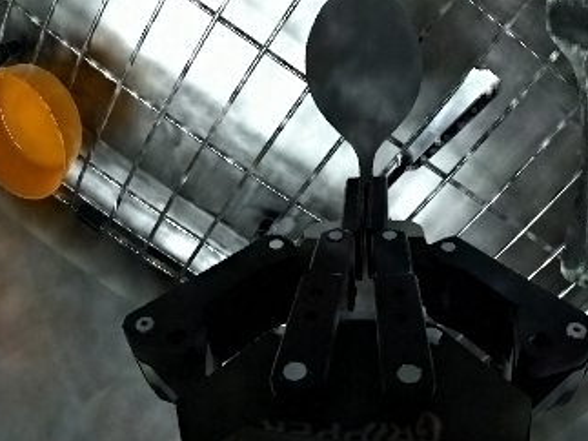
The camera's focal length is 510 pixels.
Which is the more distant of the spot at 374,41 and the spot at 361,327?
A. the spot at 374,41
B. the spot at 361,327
A
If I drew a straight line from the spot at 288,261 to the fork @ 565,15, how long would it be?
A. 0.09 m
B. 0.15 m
B
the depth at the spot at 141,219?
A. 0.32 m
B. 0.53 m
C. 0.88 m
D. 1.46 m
A
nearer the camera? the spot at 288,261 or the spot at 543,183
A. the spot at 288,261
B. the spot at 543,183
A
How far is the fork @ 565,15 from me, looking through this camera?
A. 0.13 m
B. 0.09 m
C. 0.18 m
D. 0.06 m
C
